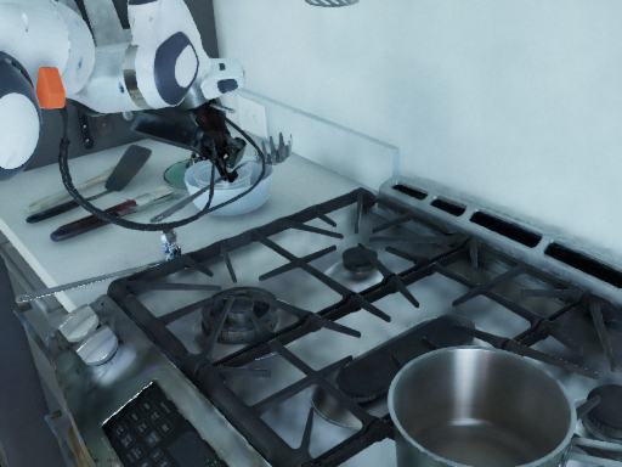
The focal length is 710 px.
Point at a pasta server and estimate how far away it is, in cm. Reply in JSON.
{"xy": [281, 155], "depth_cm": 137.1}
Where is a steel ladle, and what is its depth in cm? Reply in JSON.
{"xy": [171, 251], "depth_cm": 119.8}
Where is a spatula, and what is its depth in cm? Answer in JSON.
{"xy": [120, 172], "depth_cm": 154.0}
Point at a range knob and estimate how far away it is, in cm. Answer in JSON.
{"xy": [106, 343], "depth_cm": 97.9}
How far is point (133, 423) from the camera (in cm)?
88.0
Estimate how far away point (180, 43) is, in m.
0.999
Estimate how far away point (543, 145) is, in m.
1.097
